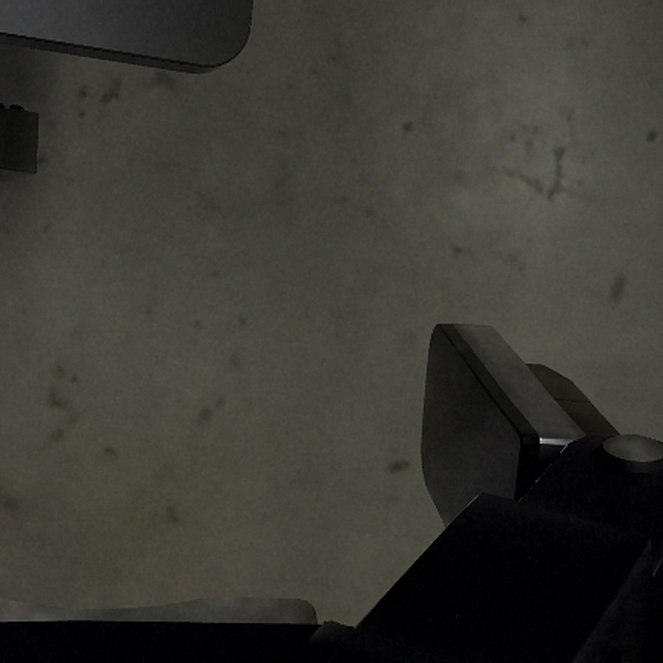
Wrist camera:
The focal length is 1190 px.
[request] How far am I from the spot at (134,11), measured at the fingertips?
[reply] 40 cm.
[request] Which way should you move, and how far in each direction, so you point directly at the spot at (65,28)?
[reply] 4 cm to the left, 2 cm up.
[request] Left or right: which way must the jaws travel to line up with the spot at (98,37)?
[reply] Left.
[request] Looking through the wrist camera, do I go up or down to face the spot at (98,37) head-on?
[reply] Up.
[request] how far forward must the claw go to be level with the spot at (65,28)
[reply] 39 cm.
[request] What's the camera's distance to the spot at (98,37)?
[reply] 52 cm.
